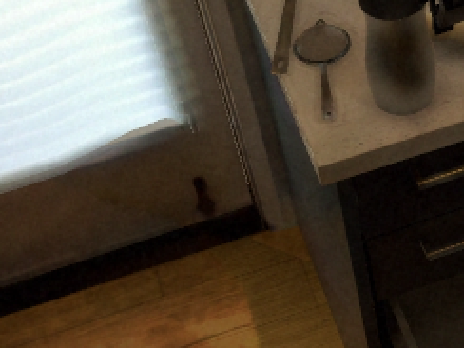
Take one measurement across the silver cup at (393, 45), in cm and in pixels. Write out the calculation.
Physical size ≈ 7.7 cm
Edge pixels: (365, 48), (431, 41)
Size in the image = √((431 − 365)² + (48 − 41)²) = 66 px
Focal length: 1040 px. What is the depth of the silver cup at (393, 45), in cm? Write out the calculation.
Distance from the camera = focal length × physical size ÷ size in the image = 1040 × 7.7 ÷ 66 = 121.3 cm
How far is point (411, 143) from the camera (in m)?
1.256
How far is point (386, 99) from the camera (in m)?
1.257
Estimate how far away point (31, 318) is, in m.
2.274
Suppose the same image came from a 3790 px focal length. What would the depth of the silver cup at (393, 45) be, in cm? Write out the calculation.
Distance from the camera = focal length × physical size ÷ size in the image = 3790 × 7.7 ÷ 66 = 442.2 cm
